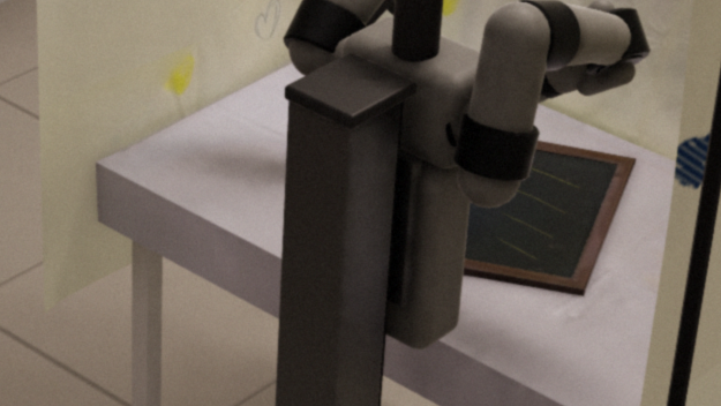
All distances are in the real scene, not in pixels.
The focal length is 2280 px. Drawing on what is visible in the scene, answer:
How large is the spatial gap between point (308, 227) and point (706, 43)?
0.564m

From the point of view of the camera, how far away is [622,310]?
10.660ft

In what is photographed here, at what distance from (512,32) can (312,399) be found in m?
0.574

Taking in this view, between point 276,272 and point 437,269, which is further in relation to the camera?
point 276,272

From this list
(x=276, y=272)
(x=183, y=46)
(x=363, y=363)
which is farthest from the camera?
(x=183, y=46)

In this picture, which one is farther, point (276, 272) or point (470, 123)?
point (276, 272)

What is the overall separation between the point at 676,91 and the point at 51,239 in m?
1.014

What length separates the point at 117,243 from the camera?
3661mm

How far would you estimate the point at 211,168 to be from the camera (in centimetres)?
351.9

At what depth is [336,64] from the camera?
2.813 metres

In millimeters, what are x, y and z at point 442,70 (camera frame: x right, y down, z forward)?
(101, -163, 2816)

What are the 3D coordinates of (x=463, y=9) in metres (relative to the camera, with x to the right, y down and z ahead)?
(0.172, -0.324, 3.819)

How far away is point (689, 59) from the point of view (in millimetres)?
2586

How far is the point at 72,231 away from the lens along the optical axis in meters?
3.565

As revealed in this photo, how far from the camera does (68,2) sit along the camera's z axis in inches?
131.98

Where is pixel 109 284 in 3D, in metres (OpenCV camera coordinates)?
(-0.501, 0.162, 4.533)

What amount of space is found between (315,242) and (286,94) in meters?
0.200

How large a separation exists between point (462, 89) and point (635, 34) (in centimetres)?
28.6

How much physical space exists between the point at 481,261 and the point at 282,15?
0.685 m

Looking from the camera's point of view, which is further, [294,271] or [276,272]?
[276,272]

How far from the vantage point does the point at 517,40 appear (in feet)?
8.927

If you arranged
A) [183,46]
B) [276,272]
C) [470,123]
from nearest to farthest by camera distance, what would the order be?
[470,123], [276,272], [183,46]

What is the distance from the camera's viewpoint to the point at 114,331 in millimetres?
4399
